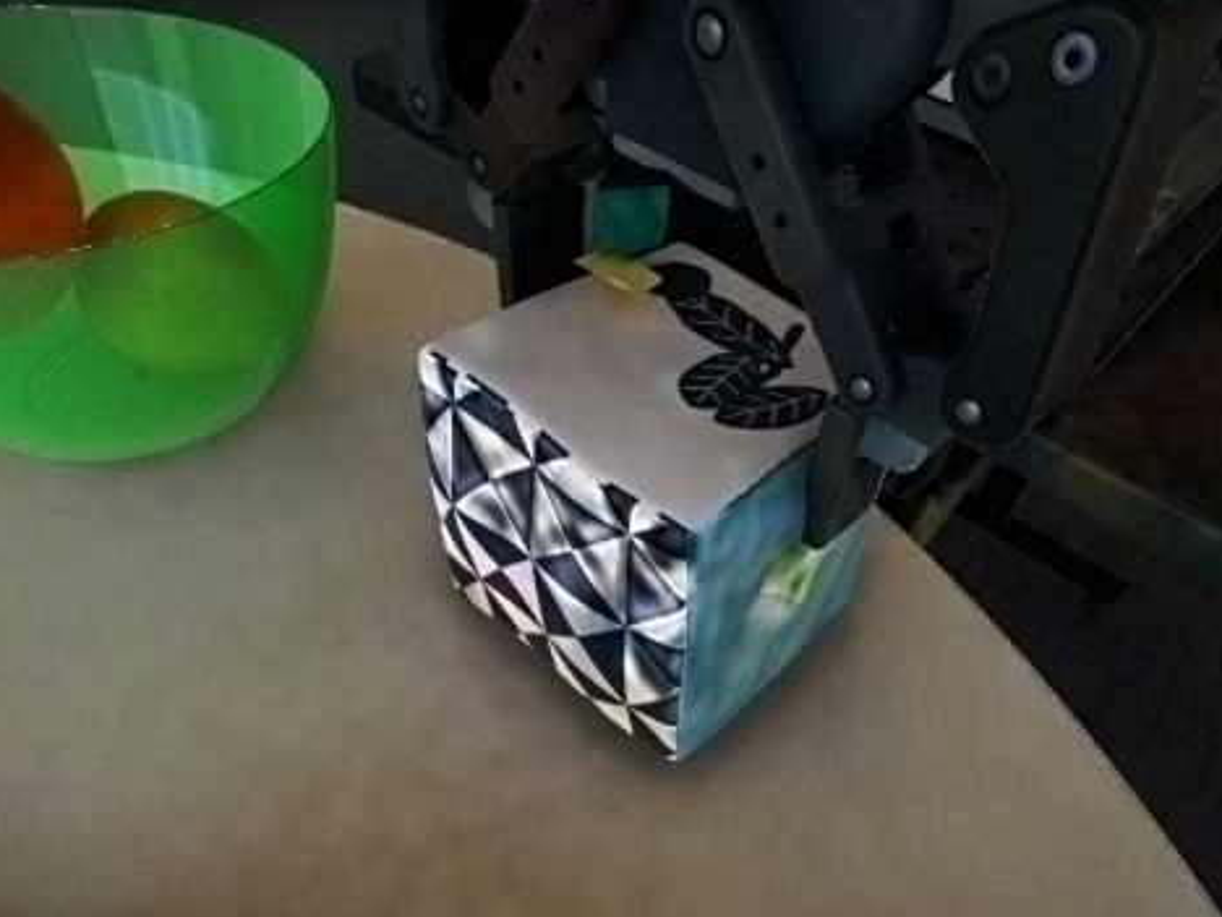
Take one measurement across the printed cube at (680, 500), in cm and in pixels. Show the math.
Physical size ~ 10.8 cm
Opposite edges: (493, 313), (814, 634)
Apparent size = sqrt((814 - 493)**2 + (634 - 313)**2) = 454 px
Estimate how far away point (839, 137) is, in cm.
12.6
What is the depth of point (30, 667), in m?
0.208
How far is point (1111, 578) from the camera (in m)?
1.579
